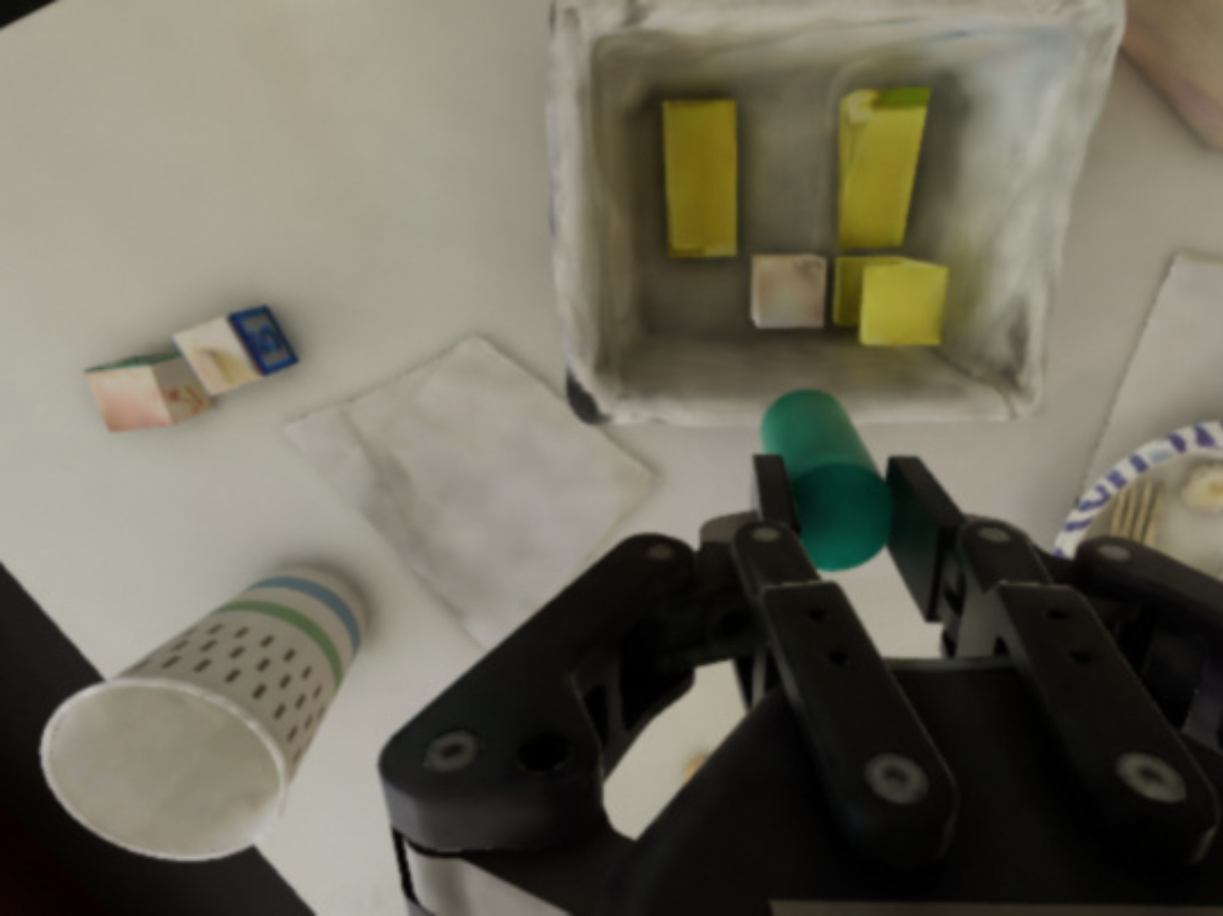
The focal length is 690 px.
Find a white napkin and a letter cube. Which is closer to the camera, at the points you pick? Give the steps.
White napkin: at (508, 506), depth ≈ 35.5 cm
Letter cube: at (221, 343), depth ≈ 29.4 cm
Comparison: 29.4 < 35.5
Answer: letter cube
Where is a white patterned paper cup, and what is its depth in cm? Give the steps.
Location: (145, 756)
Edge pixels: (174, 638), (282, 812)
Apparent span = √((282 − 174)² + (812 − 638)²) = 205 px
Real span ≈ 8.3 cm
Distance from the camera = focal length × real span / apparent span = 690 × 8.3 / 205 = 27.9 cm
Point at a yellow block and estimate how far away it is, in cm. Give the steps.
Location: (714, 129)
Edge pixels: (665, 177), (736, 177)
Apparent span = 736 − 665 = 71 px
Real span ≈ 2.9 cm
Distance from the camera = focal length × real span / apparent span = 690 × 2.9 / 71 = 28.2 cm
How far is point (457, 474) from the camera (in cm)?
34.7
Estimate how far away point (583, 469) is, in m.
0.351
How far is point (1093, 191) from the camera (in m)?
0.319
